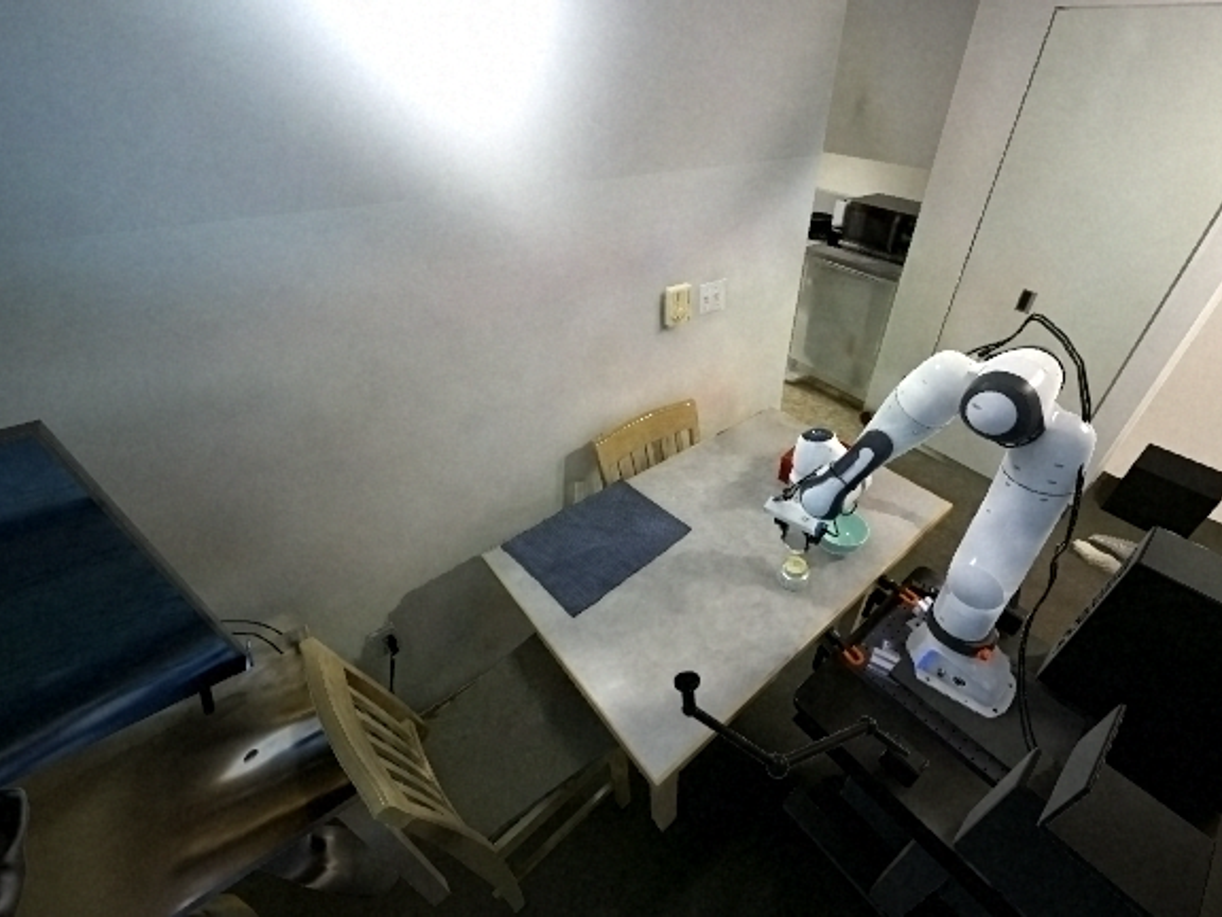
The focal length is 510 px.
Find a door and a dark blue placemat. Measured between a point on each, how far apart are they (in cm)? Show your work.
Door: at (1121, 251), depth ~ 211.0 cm
Dark blue placemat: at (565, 550), depth ~ 141.2 cm
Gap across the image ~ 238.6 cm
Depth gap = 211.0 - 141.2 = 69.8 cm
Distance = sqrt(gap across the image**2 + depth gap**2) = sqrt(238.6**2 + 69.8**2) = 248.6 cm
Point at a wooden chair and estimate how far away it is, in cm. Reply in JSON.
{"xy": [533, 720], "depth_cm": 135.4}
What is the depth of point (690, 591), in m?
1.32
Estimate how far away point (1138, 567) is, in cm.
92.1
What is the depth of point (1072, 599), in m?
2.28
